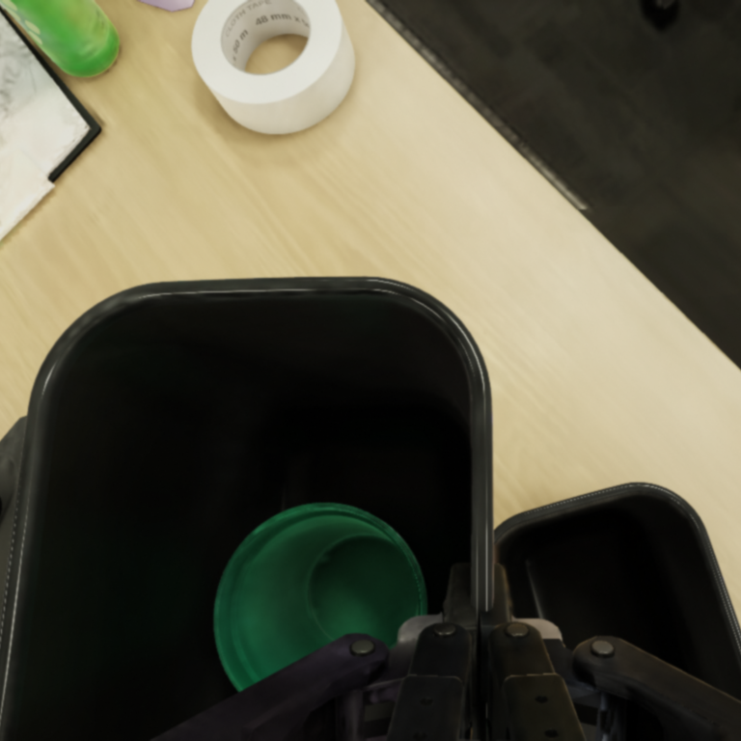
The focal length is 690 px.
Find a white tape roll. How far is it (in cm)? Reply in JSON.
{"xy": [245, 24], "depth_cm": 62.5}
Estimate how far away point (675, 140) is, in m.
1.404
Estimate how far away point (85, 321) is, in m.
0.194
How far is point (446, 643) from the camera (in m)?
0.150
